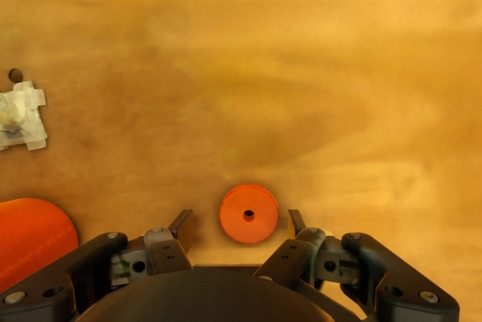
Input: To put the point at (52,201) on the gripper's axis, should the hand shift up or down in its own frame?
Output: Shift up.
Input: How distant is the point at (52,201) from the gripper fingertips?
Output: Something like 12.5 cm.
